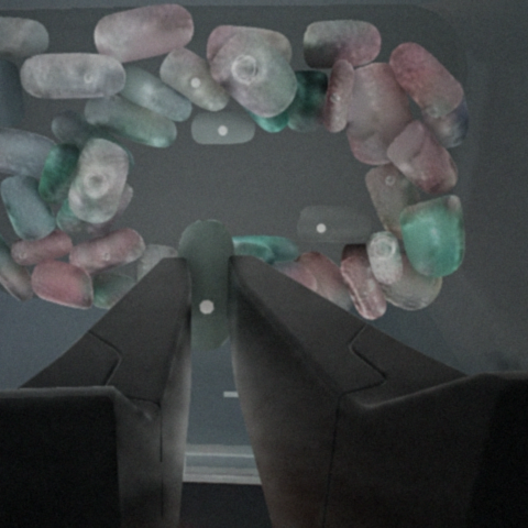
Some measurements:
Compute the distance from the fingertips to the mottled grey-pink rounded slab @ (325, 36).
8 centimetres.
